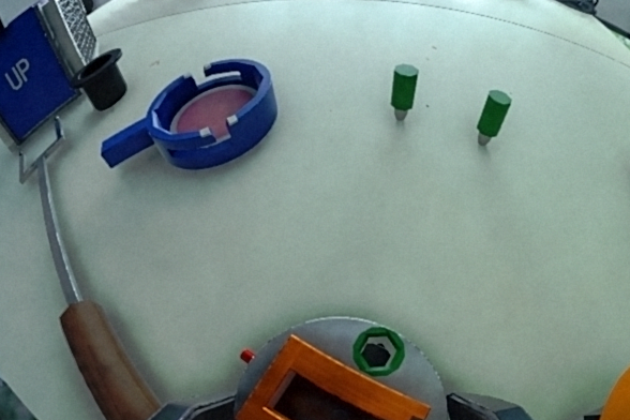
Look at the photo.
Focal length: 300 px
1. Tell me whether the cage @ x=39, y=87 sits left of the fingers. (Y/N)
Y
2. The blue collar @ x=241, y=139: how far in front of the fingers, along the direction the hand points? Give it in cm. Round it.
5 cm ahead.
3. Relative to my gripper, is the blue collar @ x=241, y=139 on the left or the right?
Pretty sure it's left.
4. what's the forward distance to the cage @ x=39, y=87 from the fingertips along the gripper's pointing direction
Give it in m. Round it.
It's 0.06 m.
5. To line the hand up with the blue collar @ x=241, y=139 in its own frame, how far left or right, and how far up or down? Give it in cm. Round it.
The gripper should go 5 cm to the left and 9 cm up.
